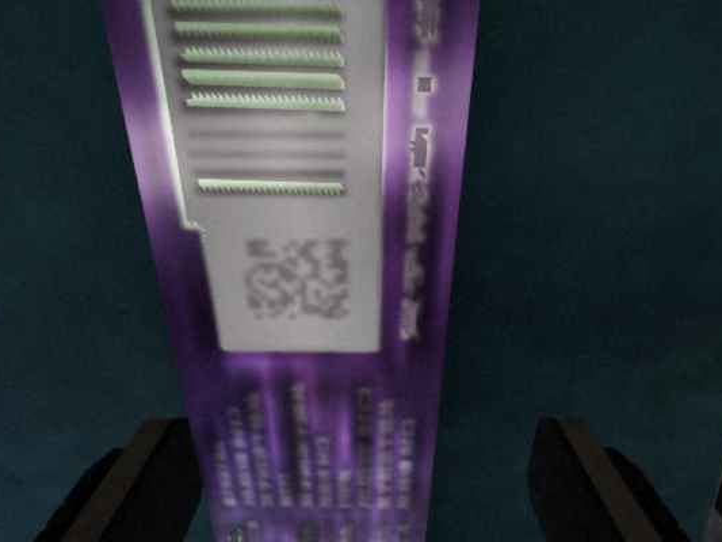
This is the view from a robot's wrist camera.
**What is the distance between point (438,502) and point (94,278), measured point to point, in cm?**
13.1cm.

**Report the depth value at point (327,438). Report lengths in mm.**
64mm.

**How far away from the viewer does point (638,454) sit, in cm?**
13.3cm.

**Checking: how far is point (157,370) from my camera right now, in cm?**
12.6cm.

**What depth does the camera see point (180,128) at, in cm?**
4.6cm.

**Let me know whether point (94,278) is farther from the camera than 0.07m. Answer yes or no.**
Yes.

